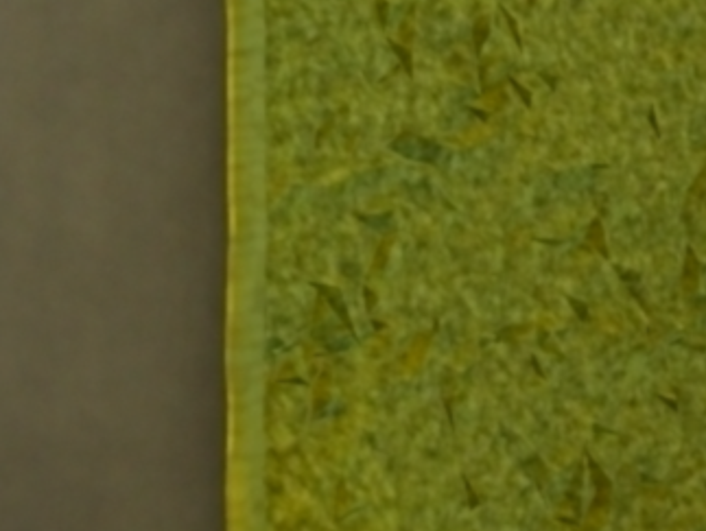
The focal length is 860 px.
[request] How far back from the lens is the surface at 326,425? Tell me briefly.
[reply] The camera is 0.101 metres from the surface at 326,425.
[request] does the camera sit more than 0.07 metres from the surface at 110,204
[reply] yes
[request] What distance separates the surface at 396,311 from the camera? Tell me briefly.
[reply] Approximately 0.109 metres.
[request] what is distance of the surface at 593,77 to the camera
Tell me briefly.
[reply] 0.129 metres or so.
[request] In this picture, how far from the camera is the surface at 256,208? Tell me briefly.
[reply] The camera is 0.102 metres from the surface at 256,208.
